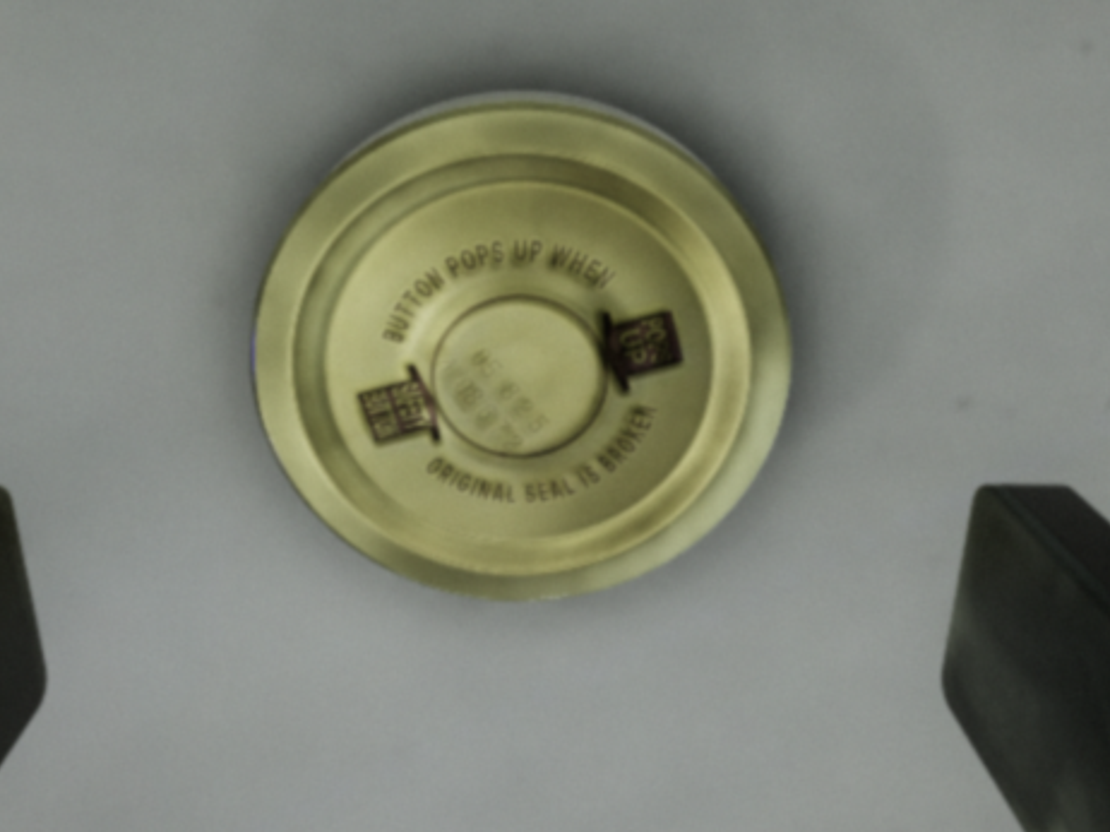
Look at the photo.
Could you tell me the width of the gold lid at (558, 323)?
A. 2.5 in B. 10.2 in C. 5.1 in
A.
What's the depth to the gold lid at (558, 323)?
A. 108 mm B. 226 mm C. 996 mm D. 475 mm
A.
